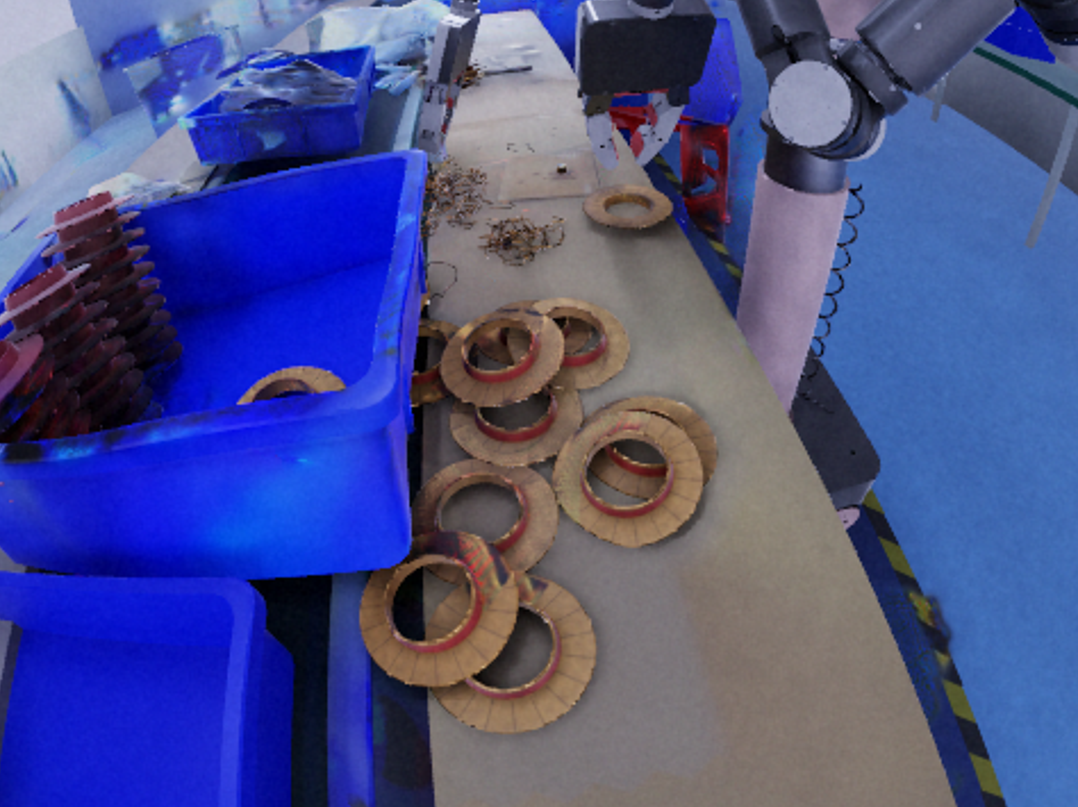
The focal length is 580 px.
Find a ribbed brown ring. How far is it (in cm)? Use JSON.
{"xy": [656, 201], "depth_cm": 84.8}
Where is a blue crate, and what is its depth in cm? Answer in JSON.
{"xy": [246, 128], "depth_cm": 111.3}
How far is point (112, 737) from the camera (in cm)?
33.3
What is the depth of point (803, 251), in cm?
86.4
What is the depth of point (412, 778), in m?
0.33
